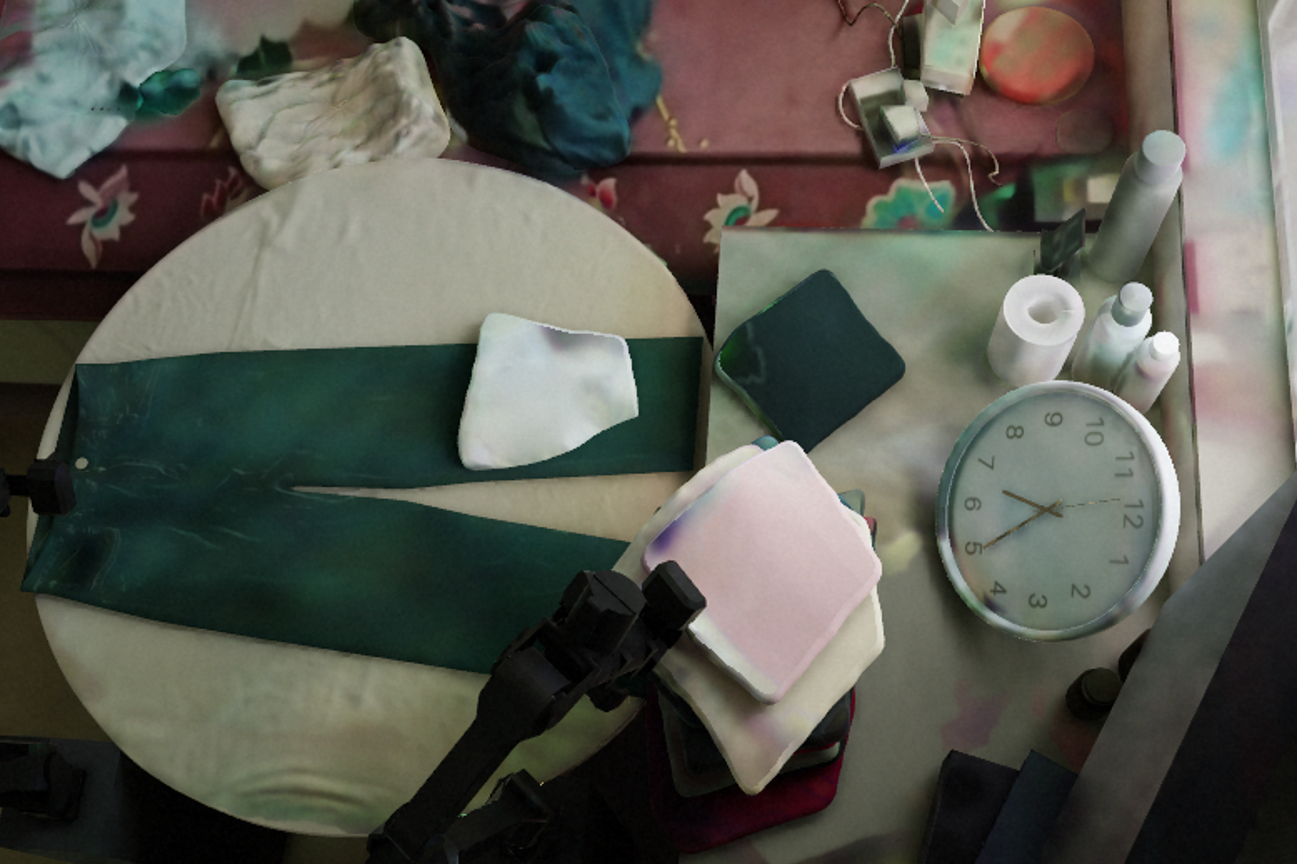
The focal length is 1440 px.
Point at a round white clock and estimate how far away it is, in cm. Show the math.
Location: (1024, 516)
Edge pixels: (1057, 380), (1057, 641)
Size in pixels = 641 - 380 = 261 px
Actual size ≈ 30.7 cm
Depth = focal length · actual size / size in pixels = 1440 · 30.7 / 261 = 169.4 cm
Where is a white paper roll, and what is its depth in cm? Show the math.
Location: (1051, 319)
Edge pixels: (997, 317), (1071, 345)
Size in pixels = √((1071 - 997)² + (345 - 317)²) = 79 px
Actual size ≈ 9.8 cm
Depth = focal length · actual size / size in pixels = 1440 · 9.8 / 79 = 178.6 cm
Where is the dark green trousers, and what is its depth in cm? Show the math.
Location: (197, 426)
Edge pixels: (358, 347), (367, 655)
Size in pixels = √((367 - 358)² + (655 - 347)²) = 308 px
Actual size ≈ 44.2 cm
Depth = focal length · actual size / size in pixels = 1440 · 44.2 / 308 = 206.6 cm
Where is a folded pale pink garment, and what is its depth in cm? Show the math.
Location: (782, 601)
Edge pixels: (690, 639), (843, 508)
Size in pixels = √((843 - 690)² + (639 - 508)²) = 201 px
Actual size ≈ 22.3 cm
Depth = focal length · actual size / size in pixels = 1440 · 22.3 / 201 = 159.8 cm
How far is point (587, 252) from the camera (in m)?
2.069
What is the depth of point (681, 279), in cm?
210.2
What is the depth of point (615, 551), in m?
1.893
